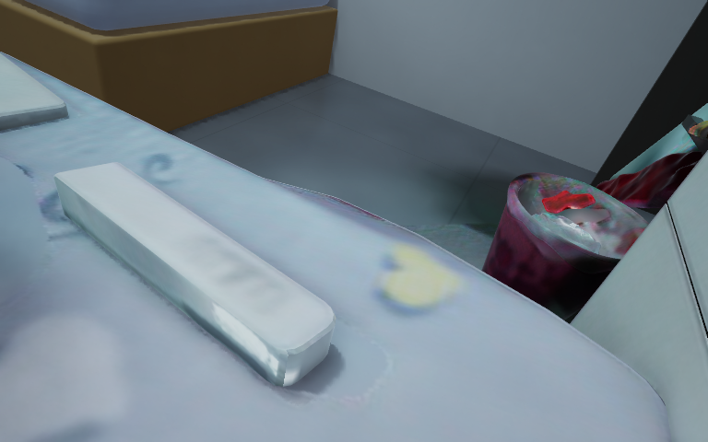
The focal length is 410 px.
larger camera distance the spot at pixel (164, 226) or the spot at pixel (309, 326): The spot at pixel (164, 226).
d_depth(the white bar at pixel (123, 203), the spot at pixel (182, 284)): 2.5 cm.
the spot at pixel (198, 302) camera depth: 16.7 cm.
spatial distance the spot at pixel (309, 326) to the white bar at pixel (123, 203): 11.0 cm.
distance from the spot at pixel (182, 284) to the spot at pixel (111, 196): 6.5 cm.
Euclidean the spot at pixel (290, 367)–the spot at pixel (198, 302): 4.7 cm.
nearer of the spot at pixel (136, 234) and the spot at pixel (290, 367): The spot at pixel (290, 367).
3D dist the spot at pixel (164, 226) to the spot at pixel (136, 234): 1.2 cm.
